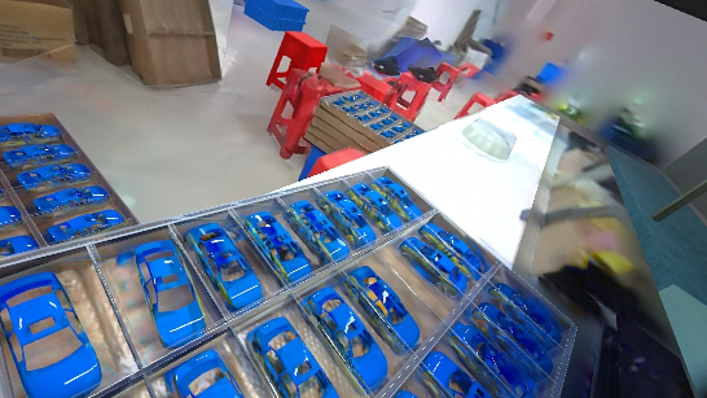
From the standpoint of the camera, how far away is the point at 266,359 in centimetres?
29.4

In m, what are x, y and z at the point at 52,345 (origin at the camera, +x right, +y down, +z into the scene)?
(-0.275, 0.132, 0.232)

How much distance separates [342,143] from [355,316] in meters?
1.28

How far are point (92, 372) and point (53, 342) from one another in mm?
56

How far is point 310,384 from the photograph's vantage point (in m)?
0.32

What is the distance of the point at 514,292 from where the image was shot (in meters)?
0.59

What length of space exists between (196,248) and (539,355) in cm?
54.3

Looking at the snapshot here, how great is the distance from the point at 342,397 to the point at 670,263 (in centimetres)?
142.1

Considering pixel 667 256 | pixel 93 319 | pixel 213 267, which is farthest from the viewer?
pixel 667 256

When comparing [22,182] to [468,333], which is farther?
[22,182]

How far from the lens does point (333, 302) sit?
1.346 feet

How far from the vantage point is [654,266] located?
3.961 ft

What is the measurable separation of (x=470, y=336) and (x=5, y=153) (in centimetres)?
97.5

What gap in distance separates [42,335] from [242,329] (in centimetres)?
17.5

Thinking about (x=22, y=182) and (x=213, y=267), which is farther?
(x=22, y=182)

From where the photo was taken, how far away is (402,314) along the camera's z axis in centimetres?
44.3

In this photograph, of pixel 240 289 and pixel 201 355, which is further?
pixel 240 289

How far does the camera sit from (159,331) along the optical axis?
0.27 meters

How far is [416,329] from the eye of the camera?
16.45 inches

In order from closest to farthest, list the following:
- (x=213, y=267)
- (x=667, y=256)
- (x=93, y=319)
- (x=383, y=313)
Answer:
(x=93, y=319), (x=213, y=267), (x=383, y=313), (x=667, y=256)

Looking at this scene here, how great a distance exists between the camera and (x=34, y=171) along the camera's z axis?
57.2 cm

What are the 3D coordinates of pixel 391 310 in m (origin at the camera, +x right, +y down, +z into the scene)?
(0.051, 0.166, 0.449)

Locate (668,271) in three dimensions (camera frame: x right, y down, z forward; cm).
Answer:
(103.0, 24.8, 113.6)
